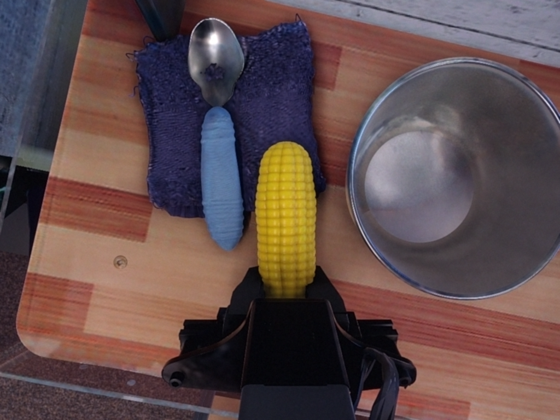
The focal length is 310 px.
dist the silver metal pot near (430, 136) to the spoon near (221, 38) (centimetres) = 14.1
line length point (264, 25) to the yellow corn cob near (284, 249) (centimetres) = 14.3
distance camera to the silver metal pot near (430, 136) (centimetres) = 19.7
extra depth of point (536, 414) over the yellow corn cob near (284, 249) (centimetres) = 4.4
point (112, 178) distance from lens (centimetres) = 18.8
depth reading for the spoon near (221, 38) (centimetres) = 17.5
point (320, 357) / point (559, 133) distance (centimetres) = 16.7
